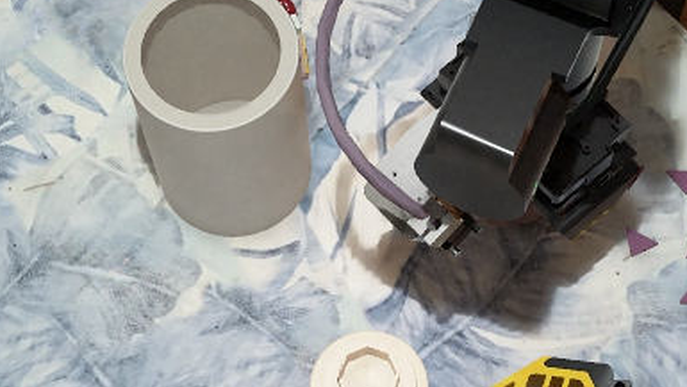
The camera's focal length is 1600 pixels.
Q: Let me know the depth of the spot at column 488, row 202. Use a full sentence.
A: From the lens, the spot at column 488, row 202 is about 0.750 metres away.
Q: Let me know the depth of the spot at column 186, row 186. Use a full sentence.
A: From the lens, the spot at column 186, row 186 is about 0.934 metres away.
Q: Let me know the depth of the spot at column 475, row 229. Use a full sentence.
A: From the lens, the spot at column 475, row 229 is about 0.845 metres away.
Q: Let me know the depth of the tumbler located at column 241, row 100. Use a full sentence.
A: From the lens, the tumbler located at column 241, row 100 is about 1.026 metres away.
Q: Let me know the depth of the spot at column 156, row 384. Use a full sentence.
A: From the lens, the spot at column 156, row 384 is about 0.955 metres away.
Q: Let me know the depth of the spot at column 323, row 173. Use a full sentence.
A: From the lens, the spot at column 323, row 173 is about 1.008 metres away.
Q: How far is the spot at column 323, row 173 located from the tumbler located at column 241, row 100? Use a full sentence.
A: As the crow flies, the spot at column 323, row 173 to the tumbler located at column 241, row 100 is 0.072 metres.
